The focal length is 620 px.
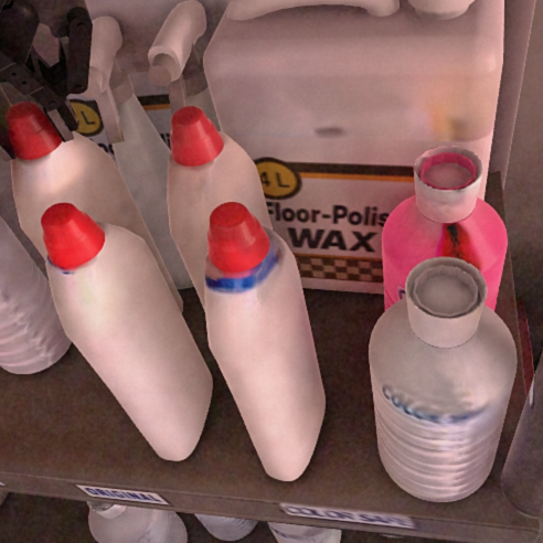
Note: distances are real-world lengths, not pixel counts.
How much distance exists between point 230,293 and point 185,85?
20.7 centimetres

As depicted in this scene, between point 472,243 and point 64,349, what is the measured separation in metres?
0.402

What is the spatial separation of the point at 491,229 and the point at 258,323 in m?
0.182

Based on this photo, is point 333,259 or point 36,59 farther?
point 333,259

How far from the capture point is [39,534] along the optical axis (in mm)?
945

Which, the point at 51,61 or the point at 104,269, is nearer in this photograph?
the point at 104,269

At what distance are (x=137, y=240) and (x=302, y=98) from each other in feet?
0.488

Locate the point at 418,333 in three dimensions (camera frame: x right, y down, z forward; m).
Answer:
(0.083, 0.035, 0.352)

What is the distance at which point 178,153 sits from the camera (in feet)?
1.280

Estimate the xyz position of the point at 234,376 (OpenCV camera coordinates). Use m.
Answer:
(-0.022, 0.063, 0.373)

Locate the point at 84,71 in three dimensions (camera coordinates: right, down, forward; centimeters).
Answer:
(-10.8, -11.5, 35.6)

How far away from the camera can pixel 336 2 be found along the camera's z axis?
16.19 inches

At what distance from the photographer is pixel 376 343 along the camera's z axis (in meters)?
0.388

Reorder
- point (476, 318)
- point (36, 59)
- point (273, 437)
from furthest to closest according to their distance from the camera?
1. point (273, 437)
2. point (36, 59)
3. point (476, 318)

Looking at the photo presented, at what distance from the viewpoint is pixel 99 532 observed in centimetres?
76.9

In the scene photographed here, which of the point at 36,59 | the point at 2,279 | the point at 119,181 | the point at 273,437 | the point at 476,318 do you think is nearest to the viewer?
the point at 476,318

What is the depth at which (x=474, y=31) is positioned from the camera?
0.383 metres

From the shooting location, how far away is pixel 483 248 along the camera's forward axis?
0.415 m

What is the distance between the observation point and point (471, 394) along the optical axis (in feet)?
1.168

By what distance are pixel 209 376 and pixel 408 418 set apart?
0.730 feet

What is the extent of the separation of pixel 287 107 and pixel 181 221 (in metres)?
0.112

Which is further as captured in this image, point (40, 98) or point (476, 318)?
point (40, 98)

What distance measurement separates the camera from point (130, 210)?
1.612ft
